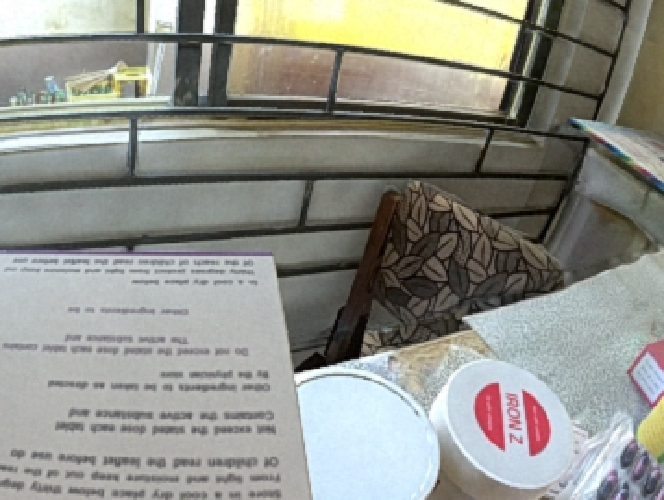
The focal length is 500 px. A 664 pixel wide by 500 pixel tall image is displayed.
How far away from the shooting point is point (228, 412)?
8.5 centimetres

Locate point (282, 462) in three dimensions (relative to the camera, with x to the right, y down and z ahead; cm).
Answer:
(-0.7, 3.6, 8.0)

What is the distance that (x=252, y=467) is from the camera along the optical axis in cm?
7.8

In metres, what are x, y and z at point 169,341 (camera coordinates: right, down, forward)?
(-0.032, 0.019, 0.094)

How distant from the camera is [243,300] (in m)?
0.107

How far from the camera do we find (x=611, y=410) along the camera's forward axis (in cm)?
39.4

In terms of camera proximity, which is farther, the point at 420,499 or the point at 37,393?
the point at 420,499

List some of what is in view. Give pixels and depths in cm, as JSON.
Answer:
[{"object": "capsule blister pack", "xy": [620, 499], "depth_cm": 25.6}]

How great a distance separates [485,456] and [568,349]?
288mm

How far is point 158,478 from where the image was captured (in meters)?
0.072

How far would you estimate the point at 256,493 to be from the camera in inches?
2.95

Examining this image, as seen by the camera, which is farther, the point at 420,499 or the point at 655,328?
the point at 655,328

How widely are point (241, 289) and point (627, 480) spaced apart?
31.4cm

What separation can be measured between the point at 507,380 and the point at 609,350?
28.9 centimetres

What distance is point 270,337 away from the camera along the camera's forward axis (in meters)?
0.101

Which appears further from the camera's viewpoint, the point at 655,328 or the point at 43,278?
the point at 655,328

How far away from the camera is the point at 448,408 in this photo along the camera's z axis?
0.231 m
